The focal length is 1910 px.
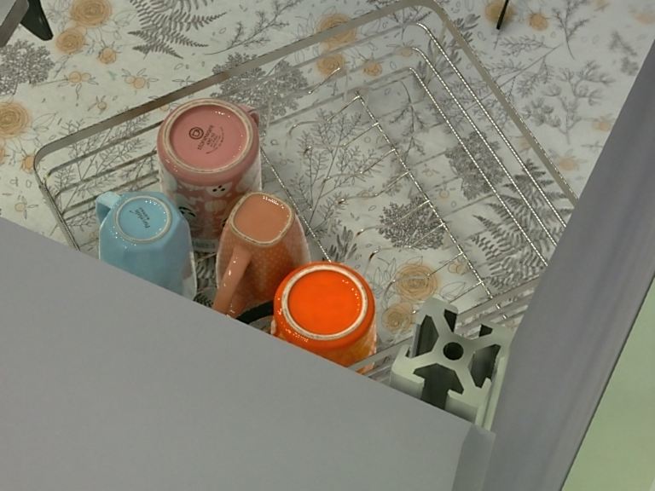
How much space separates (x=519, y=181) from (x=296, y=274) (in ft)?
0.966

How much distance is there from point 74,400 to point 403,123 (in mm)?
1111

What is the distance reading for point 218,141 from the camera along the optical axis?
1.603 meters

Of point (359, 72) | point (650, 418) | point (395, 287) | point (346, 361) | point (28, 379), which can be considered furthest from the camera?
point (650, 418)

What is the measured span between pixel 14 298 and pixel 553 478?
2.635 ft

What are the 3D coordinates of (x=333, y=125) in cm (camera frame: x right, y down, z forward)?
(0.6, -11.2, 179.1)

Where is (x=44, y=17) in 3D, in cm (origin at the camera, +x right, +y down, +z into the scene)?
(-21.5, -17.3, 145.1)

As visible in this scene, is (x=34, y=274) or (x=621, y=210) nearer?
(x=34, y=274)

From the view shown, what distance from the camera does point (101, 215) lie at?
166.7 centimetres

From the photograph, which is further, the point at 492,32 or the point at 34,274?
the point at 492,32

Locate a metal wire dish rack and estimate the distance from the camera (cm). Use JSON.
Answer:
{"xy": [494, 85], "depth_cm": 168.3}

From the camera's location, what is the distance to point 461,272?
1.665 metres

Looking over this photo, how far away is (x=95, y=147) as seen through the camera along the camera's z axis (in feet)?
5.801

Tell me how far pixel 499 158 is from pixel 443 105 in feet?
0.255

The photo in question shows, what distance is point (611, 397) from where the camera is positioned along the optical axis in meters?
2.507

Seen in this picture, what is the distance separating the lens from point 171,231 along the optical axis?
5.120 ft

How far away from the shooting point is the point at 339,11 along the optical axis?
1.861 m

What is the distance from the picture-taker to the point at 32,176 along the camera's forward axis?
1.749 m
